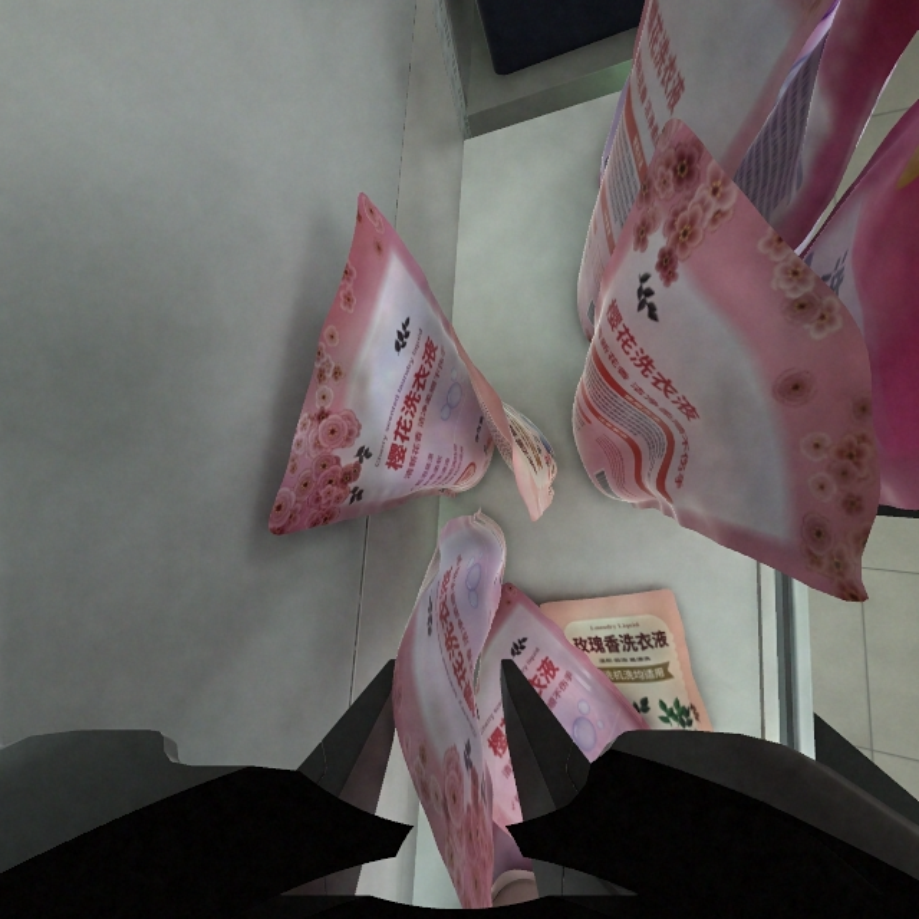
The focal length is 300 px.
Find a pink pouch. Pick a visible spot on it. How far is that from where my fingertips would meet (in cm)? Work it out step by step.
Where the fingertips would meet: at (451, 672), depth ≈ 10.6 cm
Pink pouch: at (733, 441), depth ≈ 9.9 cm
Forward = object depth − fingertip depth = 9.9 − 10.6 = -0.7 cm
Right of the fingertips ≈ 9.4 cm
Down from the fingertips ≈ -8.2 cm
Distance = √(forward² + right² + down²) = √((-0.7)² + 9.4² + (-8.2)²) = 12.5 cm
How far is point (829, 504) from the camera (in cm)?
7.0
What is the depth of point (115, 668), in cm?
7.9
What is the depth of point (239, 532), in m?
0.11
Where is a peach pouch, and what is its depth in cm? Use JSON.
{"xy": [633, 628], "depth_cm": 23.8}
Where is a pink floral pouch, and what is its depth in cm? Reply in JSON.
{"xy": [458, 767], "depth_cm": 11.6}
